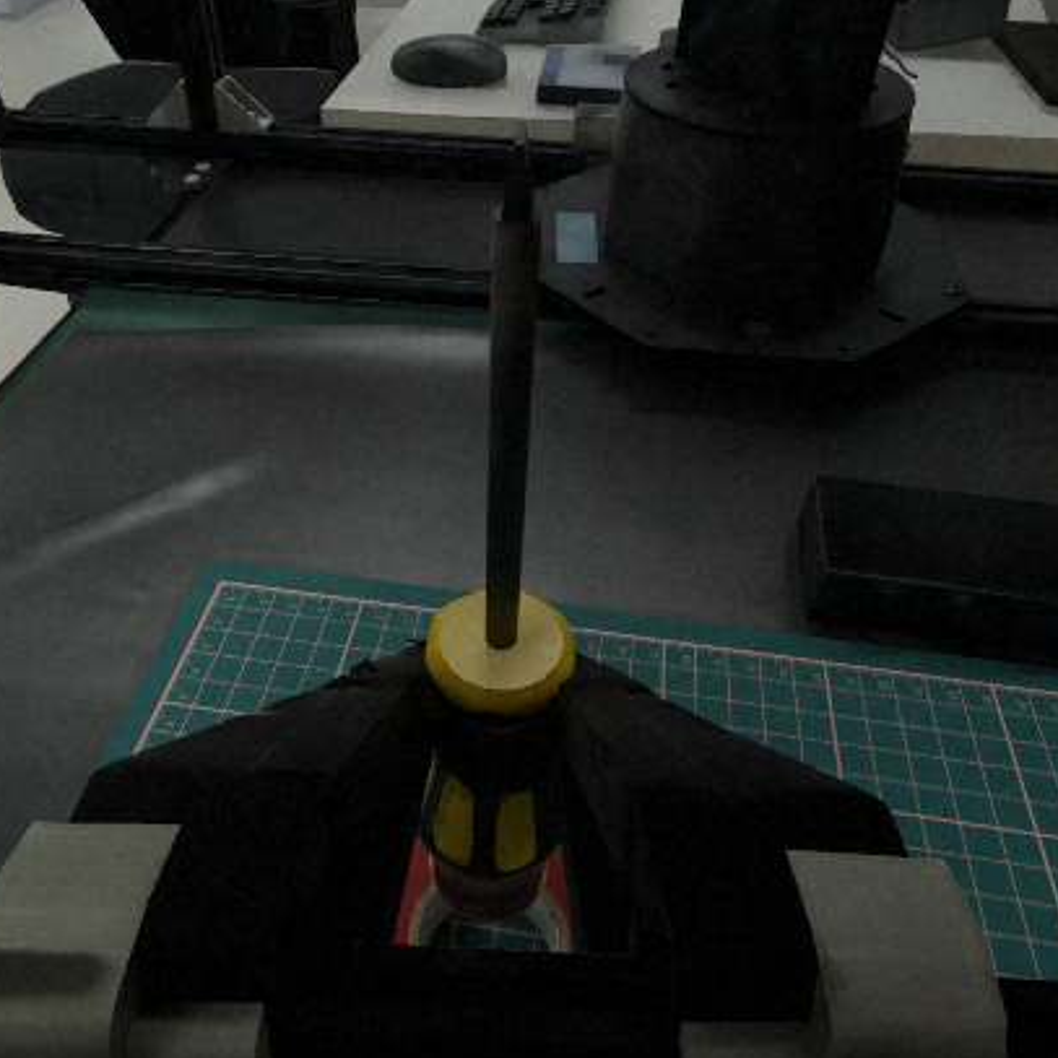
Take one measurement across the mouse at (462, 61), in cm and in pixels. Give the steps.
Physical span ≈ 9.5 cm
Opposite edges: (389, 61), (506, 61)
Span in pixels = 506 - 389 = 117 px
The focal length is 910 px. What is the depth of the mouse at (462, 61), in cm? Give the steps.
Depth = focal length * physical span / span in pixels = 910 * 9.5 / 117 = 73.9 cm
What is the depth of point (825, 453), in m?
0.368
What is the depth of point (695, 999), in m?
0.074
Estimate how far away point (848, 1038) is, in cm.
7.0
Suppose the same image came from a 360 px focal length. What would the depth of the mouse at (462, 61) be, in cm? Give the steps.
Depth = focal length * physical span / span in pixels = 360 * 9.5 / 117 = 29.2 cm
